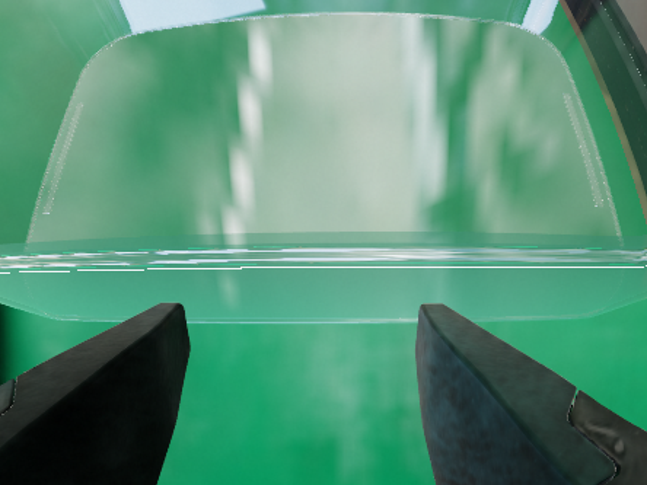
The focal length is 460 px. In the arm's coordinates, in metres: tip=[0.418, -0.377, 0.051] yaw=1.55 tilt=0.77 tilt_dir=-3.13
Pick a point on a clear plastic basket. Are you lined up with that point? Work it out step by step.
Clear plastic basket: at (200, 42)
Going straight down, the gripper lands at: (318, 379)
Error right in the picture ≈ -0.056 m
Error up in the picture ≈ 0.147 m
Picture right, in the arm's axes = (cos(yaw), sin(yaw)) = (cos(1.55), sin(1.55)) = (0.021, 1.000)
Picture up, in the arm's axes = (-sin(yaw), cos(yaw)) = (-1.000, 0.021)
Move = error right × picture right + error up × picture up = -0.056 × (0.021, 1.000) + 0.147 × (-1.000, 0.021) = (-0.148, -0.053) m
Target = tip + move = (0.418, -0.377) + (-0.148, -0.053) = (0.270, -0.430) m
Distance to move = √((-0.148)² + (-0.053)²) = 0.157 m
Lined up (within 0.02 m)? 0.157 ≥ 0.02, so no
